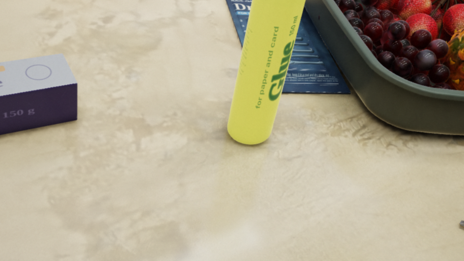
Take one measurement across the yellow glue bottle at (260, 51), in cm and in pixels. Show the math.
Actual size ≈ 4.1 cm
Edges: (242, 48), (290, 58)
Apparent size = √((290 − 242)² + (58 − 48)²) = 49 px
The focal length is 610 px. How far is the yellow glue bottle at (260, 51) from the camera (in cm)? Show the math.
Depth = focal length × actual size ÷ apparent size = 610 × 4.1 ÷ 49 = 51.0 cm
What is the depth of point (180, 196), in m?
0.50
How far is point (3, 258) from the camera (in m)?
0.43
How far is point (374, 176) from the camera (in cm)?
54.7
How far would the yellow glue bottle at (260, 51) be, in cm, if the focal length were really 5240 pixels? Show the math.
Depth = focal length × actual size ÷ apparent size = 5240 × 4.1 ÷ 49 = 438.4 cm
